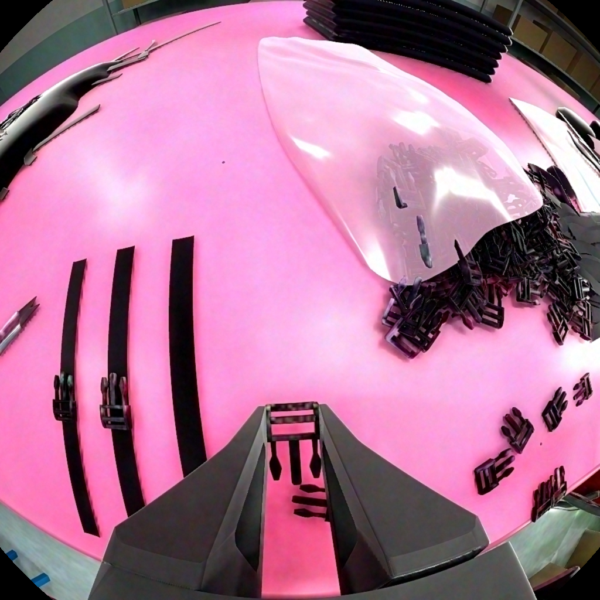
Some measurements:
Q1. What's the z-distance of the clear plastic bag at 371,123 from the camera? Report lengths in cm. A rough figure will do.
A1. Its depth is about 17 cm.

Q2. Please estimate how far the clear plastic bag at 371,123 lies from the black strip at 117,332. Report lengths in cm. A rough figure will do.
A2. Close to 24 cm.

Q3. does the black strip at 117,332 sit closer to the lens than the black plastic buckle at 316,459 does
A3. Nope

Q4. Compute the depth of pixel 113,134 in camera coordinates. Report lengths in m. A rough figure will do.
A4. It's about 0.23 m away.

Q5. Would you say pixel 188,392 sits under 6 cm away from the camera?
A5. Nope

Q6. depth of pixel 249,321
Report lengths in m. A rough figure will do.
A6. 0.16 m, roughly.

